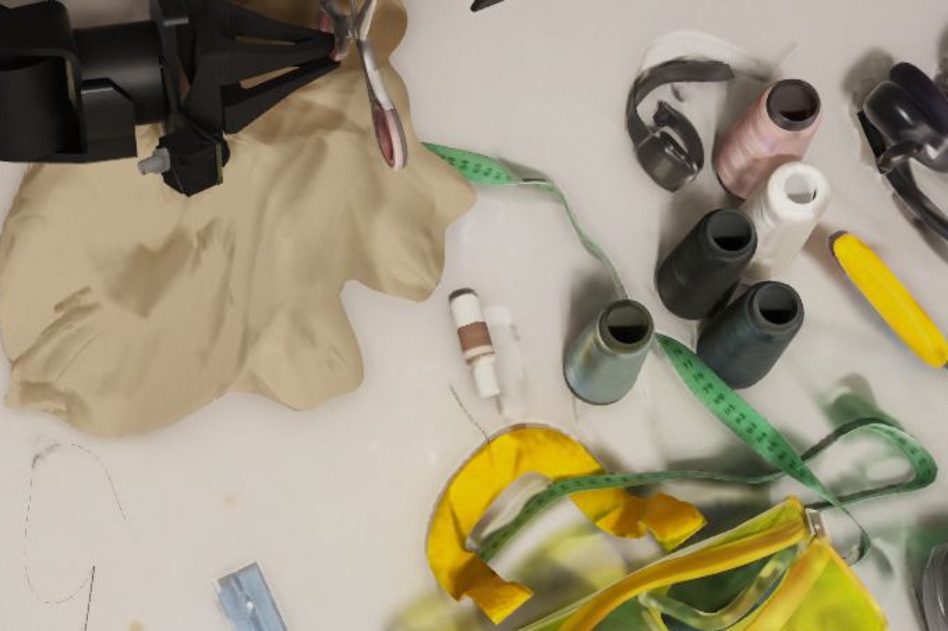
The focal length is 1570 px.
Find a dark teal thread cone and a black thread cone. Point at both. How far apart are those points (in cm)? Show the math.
Dark teal thread cone: at (727, 351), depth ≈ 99.3 cm
Black thread cone: at (722, 231), depth ≈ 98.8 cm
Offset across the image ≈ 7.6 cm
Depth offset = 99.3 − 98.8 = 0.5 cm
Total distance = √(offset across the image² + depth offset²) = √(7.6² + 0.5²) = 7.6 cm
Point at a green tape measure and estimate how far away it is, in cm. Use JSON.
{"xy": [773, 443], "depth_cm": 101.7}
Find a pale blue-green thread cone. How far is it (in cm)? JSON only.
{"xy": [608, 337], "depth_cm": 92.9}
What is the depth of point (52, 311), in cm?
103.5
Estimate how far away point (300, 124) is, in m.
1.024
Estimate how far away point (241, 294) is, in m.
1.002
